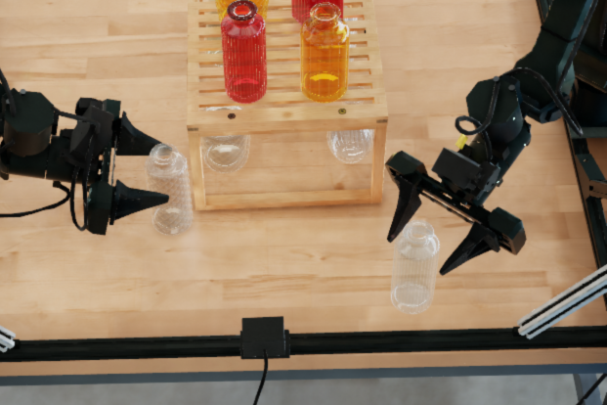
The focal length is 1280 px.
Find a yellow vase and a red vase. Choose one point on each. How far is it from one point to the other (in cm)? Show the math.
Yellow vase: pixel (329, 43), depth ≈ 152.4 cm
Red vase: pixel (247, 36), depth ≈ 151.9 cm
Offset across the image ≈ 9.8 cm
Depth offset = 152.4 − 151.9 = 0.5 cm
Straight-line distance = √(offset across the image² + depth offset²) = √(9.8² + 0.5²) = 9.8 cm
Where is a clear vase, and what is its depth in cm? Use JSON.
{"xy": [165, 161], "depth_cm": 159.8}
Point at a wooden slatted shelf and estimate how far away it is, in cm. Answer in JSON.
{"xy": [351, 117], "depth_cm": 158.5}
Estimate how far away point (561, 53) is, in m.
1.511
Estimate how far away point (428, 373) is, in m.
1.636
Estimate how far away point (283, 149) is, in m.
1.786
